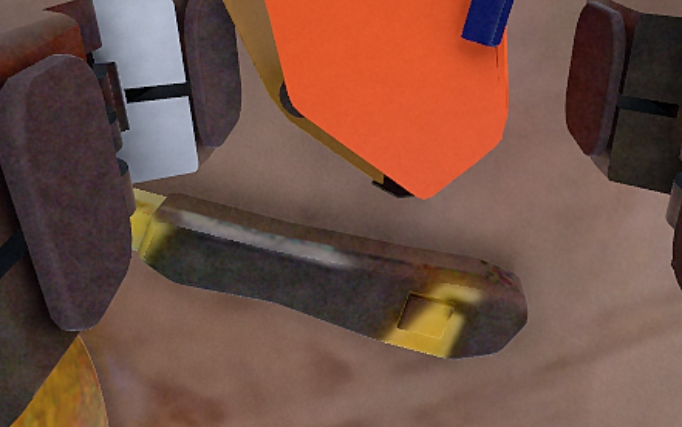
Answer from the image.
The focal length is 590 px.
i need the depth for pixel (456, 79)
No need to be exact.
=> 0.12 m
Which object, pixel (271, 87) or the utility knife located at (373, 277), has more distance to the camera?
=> The utility knife located at (373, 277)
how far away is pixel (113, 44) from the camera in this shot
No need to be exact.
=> 0.11 m
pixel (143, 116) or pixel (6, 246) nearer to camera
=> Pixel (6, 246)
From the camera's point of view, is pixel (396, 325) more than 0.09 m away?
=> Yep
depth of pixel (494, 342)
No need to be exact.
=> 0.20 m
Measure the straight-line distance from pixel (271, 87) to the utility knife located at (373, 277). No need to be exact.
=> 0.08 m
